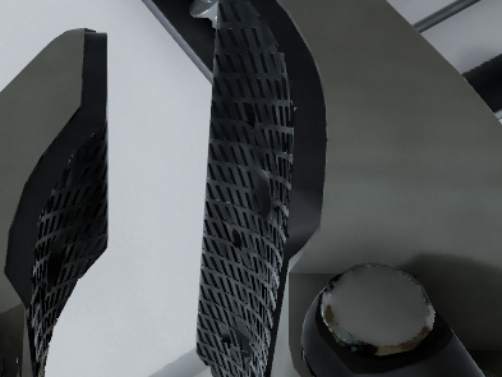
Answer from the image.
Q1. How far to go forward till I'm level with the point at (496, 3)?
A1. Estimated 34 millimeters.

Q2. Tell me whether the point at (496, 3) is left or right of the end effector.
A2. I'd say right.

